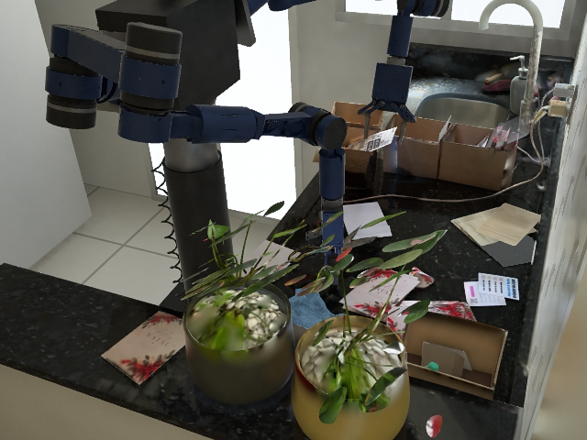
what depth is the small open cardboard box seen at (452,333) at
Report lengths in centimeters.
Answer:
109.2
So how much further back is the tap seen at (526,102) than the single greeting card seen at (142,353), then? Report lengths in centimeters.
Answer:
76.1
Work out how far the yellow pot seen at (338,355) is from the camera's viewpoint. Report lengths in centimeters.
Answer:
88.8
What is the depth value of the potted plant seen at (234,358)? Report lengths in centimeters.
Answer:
89.8
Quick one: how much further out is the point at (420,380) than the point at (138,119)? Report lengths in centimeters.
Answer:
15.1
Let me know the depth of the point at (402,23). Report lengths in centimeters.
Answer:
137.5
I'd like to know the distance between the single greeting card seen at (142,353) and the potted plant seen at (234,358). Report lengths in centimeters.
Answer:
24.7
